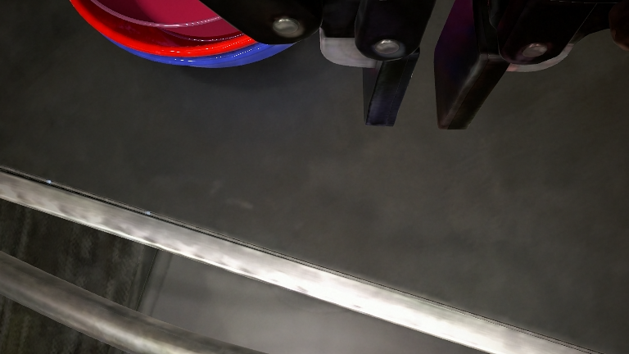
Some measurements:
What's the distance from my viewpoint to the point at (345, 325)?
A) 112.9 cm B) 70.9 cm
A) 112.9 cm

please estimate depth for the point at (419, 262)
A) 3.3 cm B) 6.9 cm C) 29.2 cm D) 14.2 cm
C) 29.2 cm

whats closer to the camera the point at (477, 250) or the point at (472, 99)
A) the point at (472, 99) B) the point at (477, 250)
A) the point at (472, 99)

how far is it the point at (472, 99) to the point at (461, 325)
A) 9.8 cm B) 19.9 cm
B) 19.9 cm

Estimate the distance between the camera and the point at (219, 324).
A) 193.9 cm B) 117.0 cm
B) 117.0 cm

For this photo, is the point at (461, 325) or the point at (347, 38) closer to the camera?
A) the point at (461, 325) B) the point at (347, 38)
B) the point at (347, 38)

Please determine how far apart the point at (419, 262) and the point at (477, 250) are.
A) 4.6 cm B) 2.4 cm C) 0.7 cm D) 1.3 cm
B) 2.4 cm

